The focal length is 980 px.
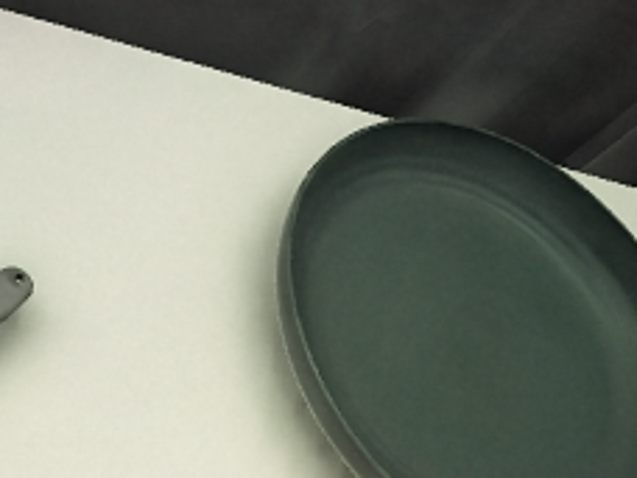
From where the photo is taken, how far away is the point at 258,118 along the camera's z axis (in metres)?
0.537

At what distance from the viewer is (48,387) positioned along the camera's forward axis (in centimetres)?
39.6

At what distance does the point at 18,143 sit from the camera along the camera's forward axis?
1.477 feet

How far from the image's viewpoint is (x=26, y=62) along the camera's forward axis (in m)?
0.478

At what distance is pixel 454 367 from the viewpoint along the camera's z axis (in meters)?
0.506

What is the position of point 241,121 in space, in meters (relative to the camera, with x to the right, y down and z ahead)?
(-0.042, -0.063, 0.529)

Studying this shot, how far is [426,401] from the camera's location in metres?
0.486

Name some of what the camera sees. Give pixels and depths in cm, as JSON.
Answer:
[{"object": "large dark grey plate", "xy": [434, 250], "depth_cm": 54.3}]

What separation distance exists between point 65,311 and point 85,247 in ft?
0.117

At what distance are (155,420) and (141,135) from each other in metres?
0.153

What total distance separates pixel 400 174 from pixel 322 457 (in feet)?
0.585

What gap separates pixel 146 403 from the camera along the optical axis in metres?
0.415

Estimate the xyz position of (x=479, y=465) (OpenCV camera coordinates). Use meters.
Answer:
(0.076, 0.109, 0.481)

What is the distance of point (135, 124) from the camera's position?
1.614 ft
